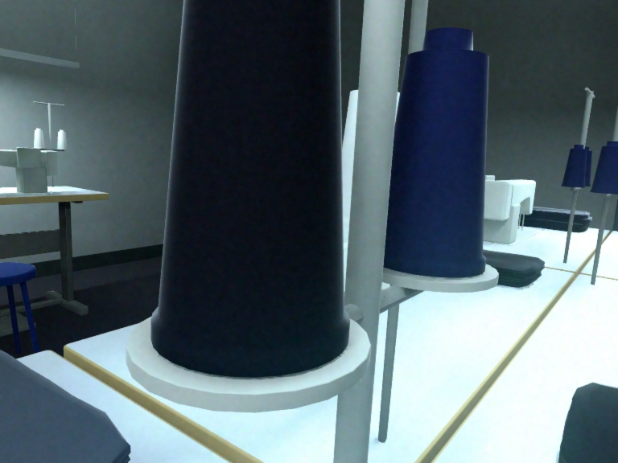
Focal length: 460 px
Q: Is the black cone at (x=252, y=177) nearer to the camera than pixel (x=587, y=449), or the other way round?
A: the black cone at (x=252, y=177)
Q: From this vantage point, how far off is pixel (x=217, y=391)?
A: 11.2 centimetres
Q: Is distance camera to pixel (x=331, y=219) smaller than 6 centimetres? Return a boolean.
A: false
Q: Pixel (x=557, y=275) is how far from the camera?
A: 129.0 centimetres
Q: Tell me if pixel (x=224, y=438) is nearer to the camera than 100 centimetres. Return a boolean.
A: true
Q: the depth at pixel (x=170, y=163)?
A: 13.0 centimetres
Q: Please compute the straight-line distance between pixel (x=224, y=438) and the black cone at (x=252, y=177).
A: 44.4 centimetres
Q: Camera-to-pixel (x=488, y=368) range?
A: 68.3 centimetres
